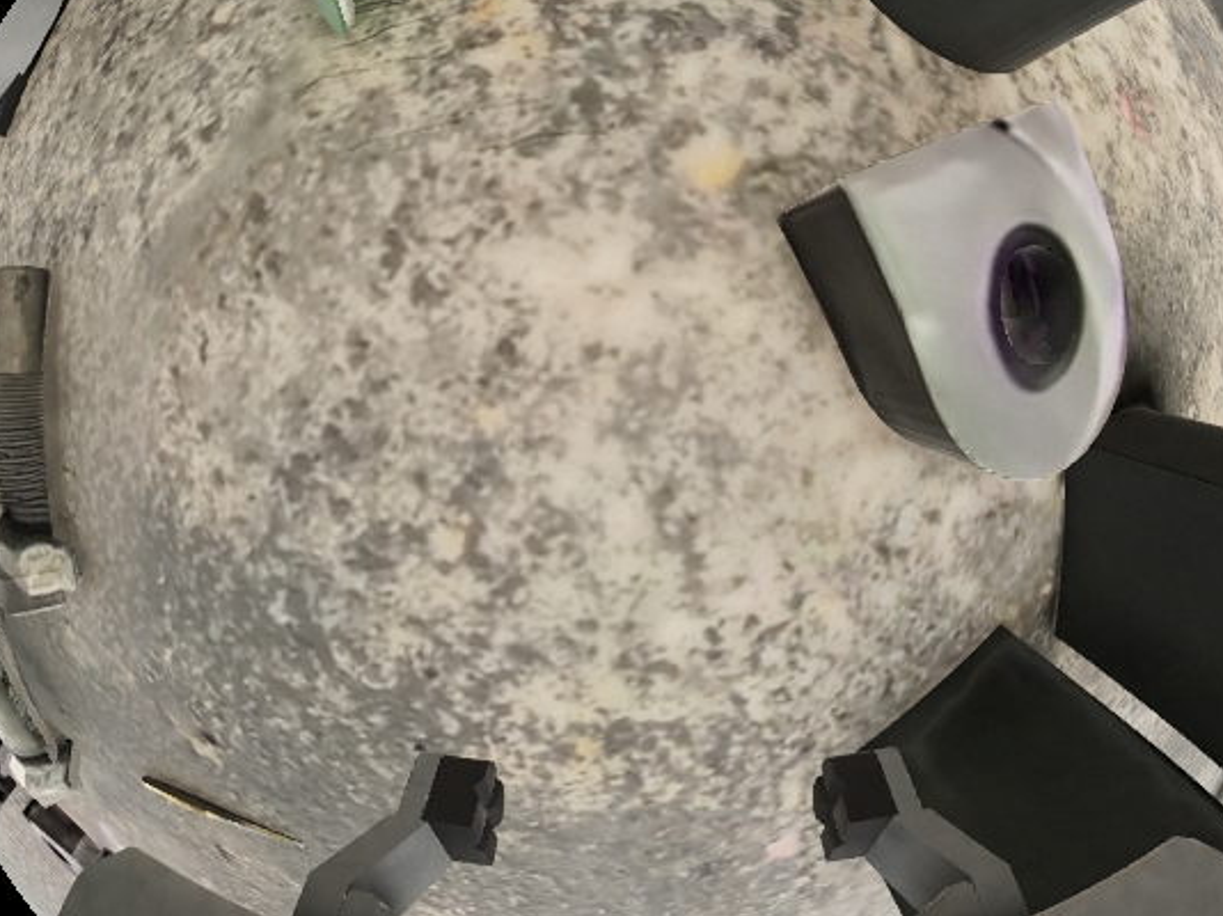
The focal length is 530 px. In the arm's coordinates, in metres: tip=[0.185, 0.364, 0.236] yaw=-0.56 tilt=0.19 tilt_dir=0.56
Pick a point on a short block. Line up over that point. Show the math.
Short block: pixel (1011, 360)
Going straight down, the gripper lands at: (626, 535)
Gap right in the picture ≈ 0.138 m
Gap up in the picture ≈ 0.081 m
Picture right, in the arm's axes = (cos(yaw), sin(yaw)) = (cos(-0.56), sin(-0.56)) = (0.847, -0.531)
Picture up, in the arm's axes = (-sin(yaw), cos(yaw)) = (0.531, 0.847)
Move = gap right × picture right + gap up × picture up = 0.138 × (0.847, -0.531) + 0.081 × (0.531, 0.847) = (0.160, -0.005) m
Goal = tip + move = (0.185, 0.364) + (0.160, -0.005) = (0.345, 0.359) m
Length of the move = √(0.160² + (-0.005)²) = 0.160 m
Lined up to begin with (within 0.02 m)? 0.160 ≥ 0.02, so no
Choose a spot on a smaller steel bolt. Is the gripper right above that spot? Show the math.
Smaller steel bolt: pixel (62, 557)
Going straight down, the gripper lands at: (626, 535)
Gap right in the picture ≈ -0.350 m
Gap up in the picture ≈ -0.019 m
Picture right, in the arm's axes = (cos(yaw), sin(yaw)) = (cos(-0.56), sin(-0.56)) = (0.847, -0.531)
Picture up, in the arm's axes = (-sin(yaw), cos(yaw)) = (0.531, 0.847)
Move = gap right × picture right + gap up × picture up = -0.350 × (0.847, -0.531) + (-0.019) × (0.531, 0.847) = (-0.307, 0.170) m
Goal = tip + move = (0.185, 0.364) + (-0.307, 0.170) = (-0.122, 0.534) m
Length of the move = √((-0.307)² + 0.170²) = 0.351 m
Lined up (within 0.02 m)? 0.351 ≥ 0.02, so no
